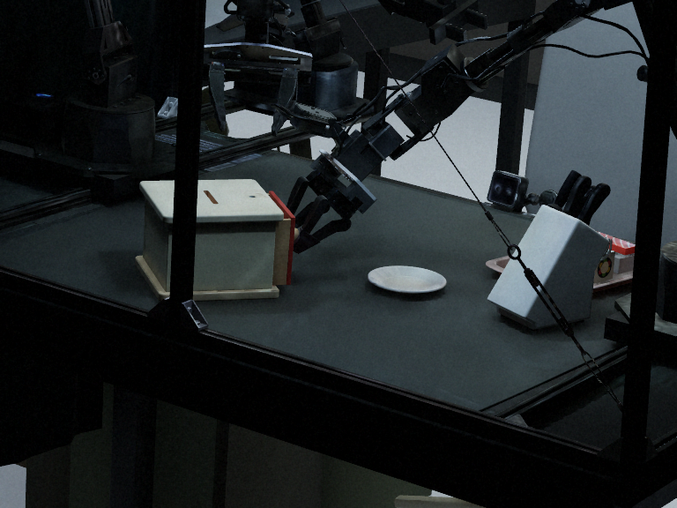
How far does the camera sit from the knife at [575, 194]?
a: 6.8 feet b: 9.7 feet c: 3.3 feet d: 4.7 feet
b
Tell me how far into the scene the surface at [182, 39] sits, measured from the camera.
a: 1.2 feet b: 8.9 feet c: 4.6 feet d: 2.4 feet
b
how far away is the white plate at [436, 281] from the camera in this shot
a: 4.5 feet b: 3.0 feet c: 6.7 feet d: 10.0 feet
d
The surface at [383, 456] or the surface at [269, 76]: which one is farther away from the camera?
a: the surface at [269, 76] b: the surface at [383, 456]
a
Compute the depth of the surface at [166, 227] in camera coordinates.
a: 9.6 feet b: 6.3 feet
a
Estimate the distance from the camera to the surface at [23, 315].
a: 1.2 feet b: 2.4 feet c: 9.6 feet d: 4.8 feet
c
